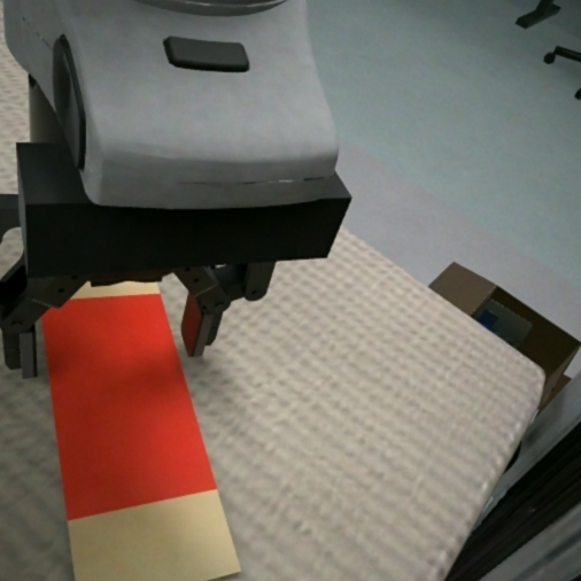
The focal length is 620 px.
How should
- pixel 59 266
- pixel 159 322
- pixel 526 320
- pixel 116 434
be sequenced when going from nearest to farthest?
pixel 59 266
pixel 116 434
pixel 159 322
pixel 526 320

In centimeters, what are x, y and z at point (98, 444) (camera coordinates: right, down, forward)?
(-9.1, 7.3, 29.6)

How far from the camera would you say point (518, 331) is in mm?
1149

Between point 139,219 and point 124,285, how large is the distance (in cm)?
21.7

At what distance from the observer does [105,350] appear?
0.334 metres

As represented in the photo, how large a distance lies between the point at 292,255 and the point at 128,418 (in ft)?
0.523

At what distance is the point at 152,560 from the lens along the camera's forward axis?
0.871ft

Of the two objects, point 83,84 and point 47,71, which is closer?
point 83,84

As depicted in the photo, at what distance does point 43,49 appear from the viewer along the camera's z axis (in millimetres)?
164

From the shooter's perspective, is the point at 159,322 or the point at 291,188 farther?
the point at 159,322

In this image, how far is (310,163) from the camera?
0.158 meters

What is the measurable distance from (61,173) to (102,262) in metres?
0.026

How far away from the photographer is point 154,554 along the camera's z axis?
0.878 feet

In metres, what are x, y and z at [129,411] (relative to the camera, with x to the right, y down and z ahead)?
(-0.081, 0.061, 0.312)

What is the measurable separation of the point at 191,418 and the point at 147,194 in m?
0.196

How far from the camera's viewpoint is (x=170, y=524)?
0.914 feet

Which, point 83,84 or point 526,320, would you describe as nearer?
point 83,84

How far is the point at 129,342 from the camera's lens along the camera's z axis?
1.122 ft

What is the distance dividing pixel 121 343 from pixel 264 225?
0.613 ft

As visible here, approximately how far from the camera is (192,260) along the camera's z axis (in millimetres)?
180

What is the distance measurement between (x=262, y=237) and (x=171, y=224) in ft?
0.095

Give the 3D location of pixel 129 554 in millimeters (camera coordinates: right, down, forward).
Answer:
(-69, 112, 265)

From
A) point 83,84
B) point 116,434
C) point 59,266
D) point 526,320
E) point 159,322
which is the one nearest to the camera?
point 83,84
